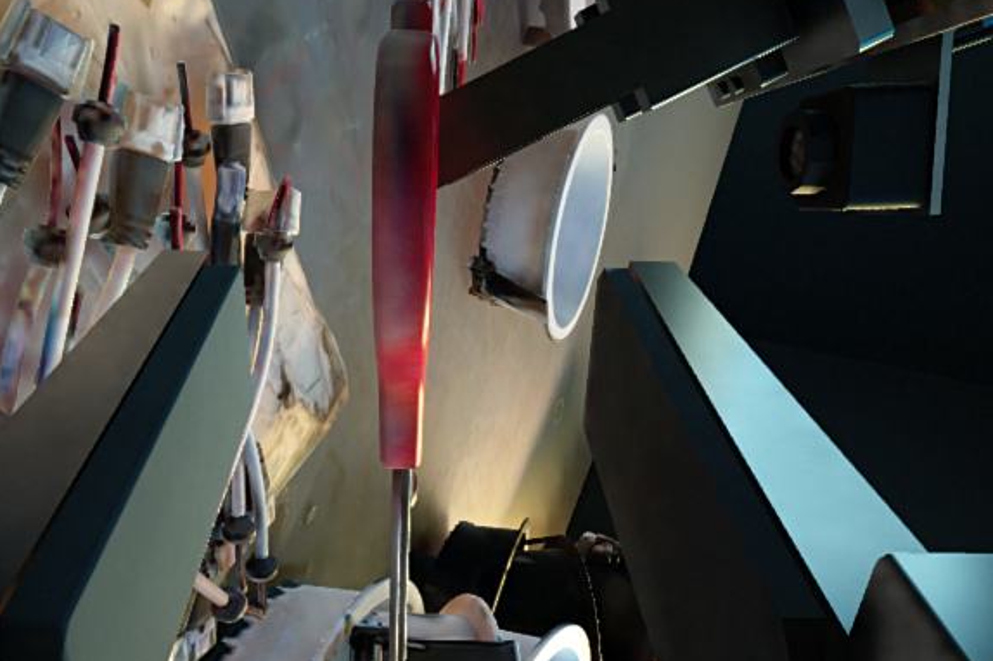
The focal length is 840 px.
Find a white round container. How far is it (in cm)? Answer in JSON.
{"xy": [552, 186], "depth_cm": 41.8}
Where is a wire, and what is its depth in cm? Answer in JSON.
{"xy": [101, 115], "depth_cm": 16.5}
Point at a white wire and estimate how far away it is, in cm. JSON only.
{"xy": [45, 44], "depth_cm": 15.7}
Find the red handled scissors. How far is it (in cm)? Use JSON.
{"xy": [407, 243], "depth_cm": 9.7}
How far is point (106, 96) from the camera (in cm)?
16.8
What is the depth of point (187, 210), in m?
0.219
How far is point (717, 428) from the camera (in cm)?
5.0
